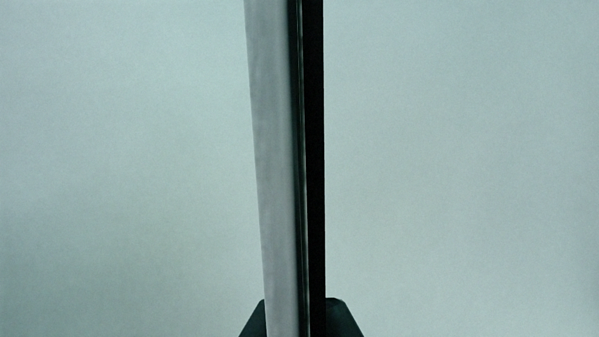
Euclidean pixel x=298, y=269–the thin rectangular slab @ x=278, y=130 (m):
0.015
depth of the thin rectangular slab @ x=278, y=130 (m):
0.052
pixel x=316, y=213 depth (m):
0.067
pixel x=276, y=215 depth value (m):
0.056
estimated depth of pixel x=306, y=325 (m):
0.063
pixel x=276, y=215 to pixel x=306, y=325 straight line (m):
0.014
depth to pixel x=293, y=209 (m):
0.056
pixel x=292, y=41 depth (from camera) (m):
0.048
